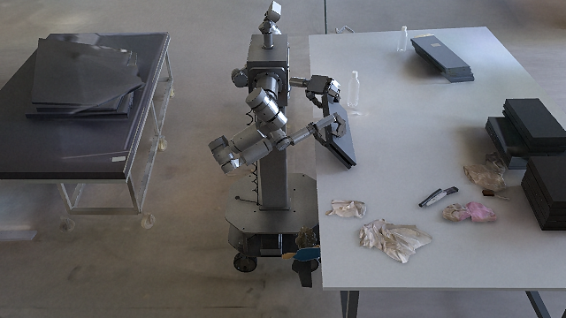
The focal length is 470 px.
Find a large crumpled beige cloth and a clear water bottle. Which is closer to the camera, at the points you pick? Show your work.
Large crumpled beige cloth: pixel (391, 235), depth ≈ 186.2 cm
Clear water bottle: pixel (353, 99), depth ≈ 268.7 cm
Depths: 186.2 < 268.7
Answer: large crumpled beige cloth
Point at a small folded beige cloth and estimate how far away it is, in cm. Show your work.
Pixel: (359, 209)
Edge pixels: (333, 207), (366, 209)
Apparent size = √((366 - 333)² + (209 - 207)²) = 33 px
Actual size ≈ 13.8 cm
Distance = focal length · actual size / apparent size = 470 · 13.8 / 33 = 196.5 cm
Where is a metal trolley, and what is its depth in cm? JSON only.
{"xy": [98, 210], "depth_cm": 303.8}
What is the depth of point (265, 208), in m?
2.626
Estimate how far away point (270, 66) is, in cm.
204.6
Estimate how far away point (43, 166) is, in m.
2.819
